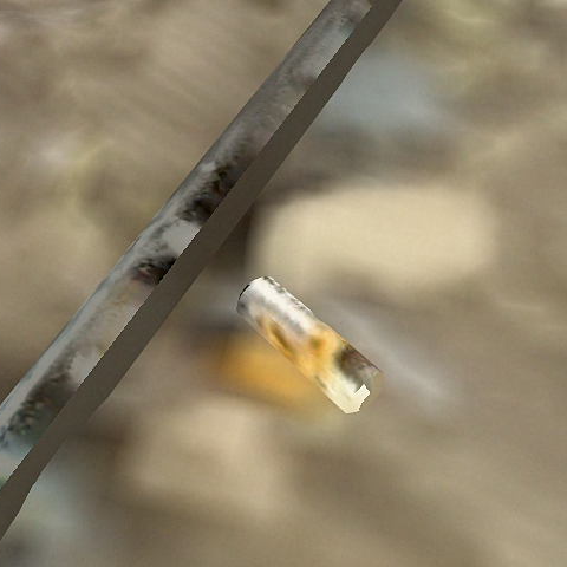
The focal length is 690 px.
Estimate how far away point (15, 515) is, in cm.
14.0
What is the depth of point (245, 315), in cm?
16.3
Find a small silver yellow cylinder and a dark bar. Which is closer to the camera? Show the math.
Small silver yellow cylinder: pixel (318, 352), depth ≈ 15.0 cm
Dark bar: pixel (339, 32), depth ≈ 19.3 cm
Depths: 15.0 < 19.3
Answer: small silver yellow cylinder
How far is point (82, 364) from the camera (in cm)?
14.7
